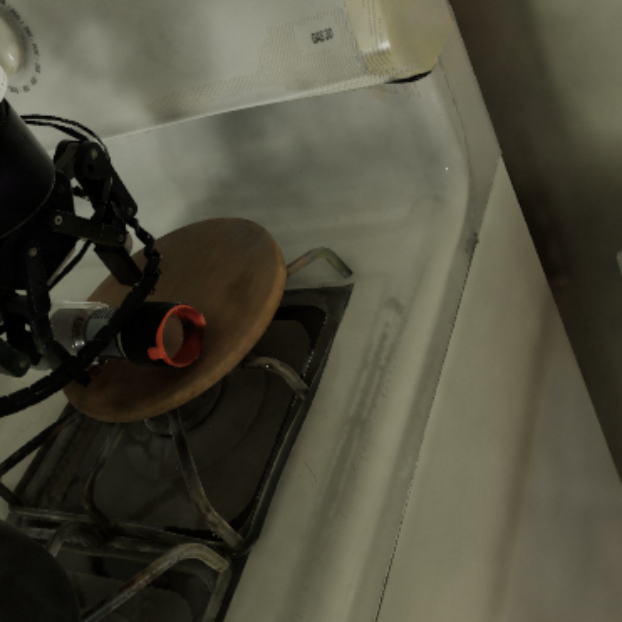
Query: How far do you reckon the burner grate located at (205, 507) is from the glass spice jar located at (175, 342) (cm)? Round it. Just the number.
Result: 11
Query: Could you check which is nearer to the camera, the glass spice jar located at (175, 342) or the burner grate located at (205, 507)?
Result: burner grate
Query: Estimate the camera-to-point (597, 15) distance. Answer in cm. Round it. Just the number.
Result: 63
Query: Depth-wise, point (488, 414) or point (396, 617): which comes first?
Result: point (396, 617)
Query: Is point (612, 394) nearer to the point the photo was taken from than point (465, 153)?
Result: no
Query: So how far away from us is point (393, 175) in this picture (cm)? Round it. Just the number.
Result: 54
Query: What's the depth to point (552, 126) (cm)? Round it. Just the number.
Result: 72
